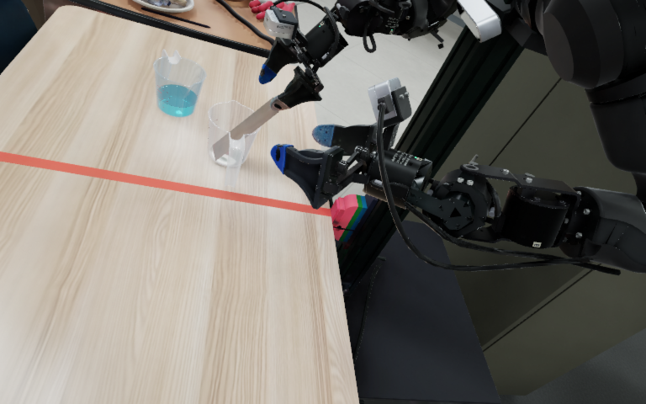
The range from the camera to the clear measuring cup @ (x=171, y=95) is 30 inches.
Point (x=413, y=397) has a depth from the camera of 32 inches.
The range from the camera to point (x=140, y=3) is 40 inches.
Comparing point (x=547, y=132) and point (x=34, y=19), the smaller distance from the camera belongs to point (x=547, y=132).
